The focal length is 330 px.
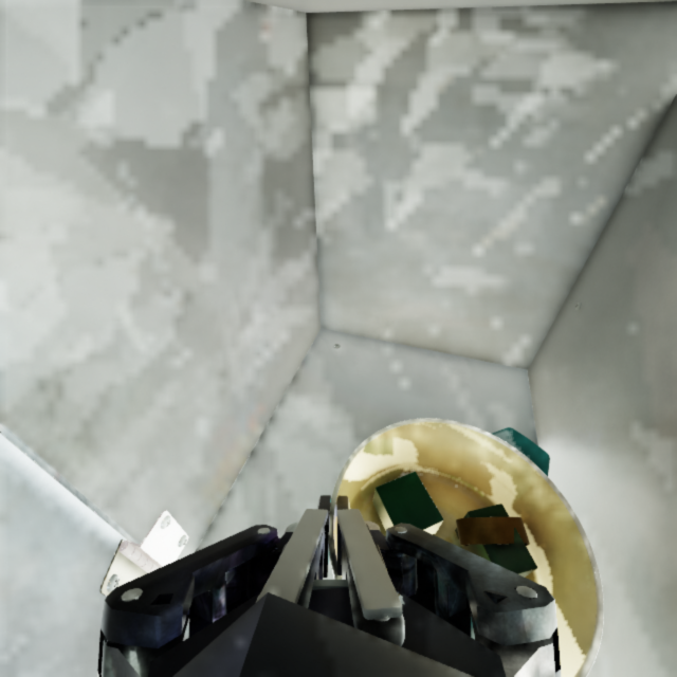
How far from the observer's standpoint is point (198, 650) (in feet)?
0.27

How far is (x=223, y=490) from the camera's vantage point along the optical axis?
0.26 meters

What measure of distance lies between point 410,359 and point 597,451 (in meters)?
0.19

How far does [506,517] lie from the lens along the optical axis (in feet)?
0.62

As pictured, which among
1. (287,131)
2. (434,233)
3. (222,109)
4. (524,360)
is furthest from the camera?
(524,360)

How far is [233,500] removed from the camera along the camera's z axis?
0.844ft

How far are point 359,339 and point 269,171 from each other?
22.0cm

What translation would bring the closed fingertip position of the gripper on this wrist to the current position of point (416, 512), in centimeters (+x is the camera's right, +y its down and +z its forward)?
(4.9, 0.9, 1.9)

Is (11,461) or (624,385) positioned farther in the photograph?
(624,385)

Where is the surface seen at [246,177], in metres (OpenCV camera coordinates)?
(-0.056, -0.098, 0.203)

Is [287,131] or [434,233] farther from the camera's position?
[434,233]

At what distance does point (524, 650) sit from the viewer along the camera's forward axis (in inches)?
3.41

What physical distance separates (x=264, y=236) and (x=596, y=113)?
0.767ft

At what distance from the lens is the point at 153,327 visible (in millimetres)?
156

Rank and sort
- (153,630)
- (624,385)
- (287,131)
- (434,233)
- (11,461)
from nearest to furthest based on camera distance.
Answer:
(153,630) → (11,461) → (624,385) → (287,131) → (434,233)

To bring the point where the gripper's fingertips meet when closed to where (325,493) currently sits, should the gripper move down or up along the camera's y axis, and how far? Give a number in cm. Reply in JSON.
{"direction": "down", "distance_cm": 2.6}

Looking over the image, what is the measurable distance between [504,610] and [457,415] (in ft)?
0.79

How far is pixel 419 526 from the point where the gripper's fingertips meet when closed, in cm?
5.3

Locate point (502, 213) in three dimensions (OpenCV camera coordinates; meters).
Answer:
(0.134, -0.102, 0.271)

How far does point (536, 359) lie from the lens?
1.114ft

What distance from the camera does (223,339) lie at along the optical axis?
214 mm

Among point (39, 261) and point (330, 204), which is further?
point (330, 204)

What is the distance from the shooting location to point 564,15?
19.5 centimetres

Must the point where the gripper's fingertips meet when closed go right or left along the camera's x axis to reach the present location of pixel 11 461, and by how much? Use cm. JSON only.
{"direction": "left", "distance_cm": 11.4}

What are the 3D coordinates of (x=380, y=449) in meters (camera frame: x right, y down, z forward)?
(0.027, 0.070, 0.211)

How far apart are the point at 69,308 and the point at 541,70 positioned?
0.957 feet

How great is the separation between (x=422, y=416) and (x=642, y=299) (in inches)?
7.23
